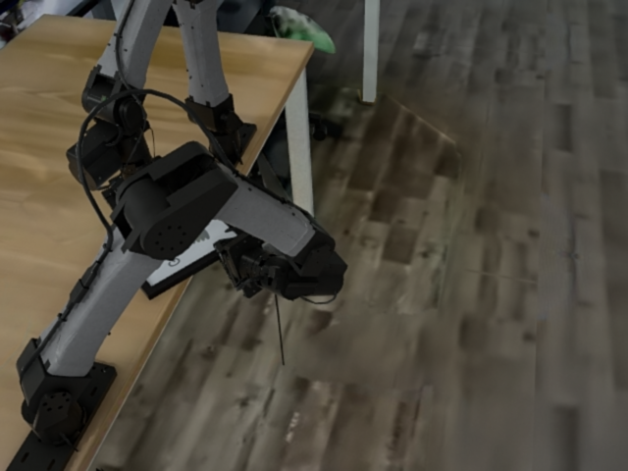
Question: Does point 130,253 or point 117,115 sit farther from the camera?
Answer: point 117,115

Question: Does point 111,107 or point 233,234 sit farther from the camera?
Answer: point 233,234

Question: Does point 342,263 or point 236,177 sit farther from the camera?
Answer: point 342,263

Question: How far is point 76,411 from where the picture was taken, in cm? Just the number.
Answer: 80.6

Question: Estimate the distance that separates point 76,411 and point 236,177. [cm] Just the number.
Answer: 39.3

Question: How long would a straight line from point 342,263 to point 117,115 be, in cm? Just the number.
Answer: 41.0

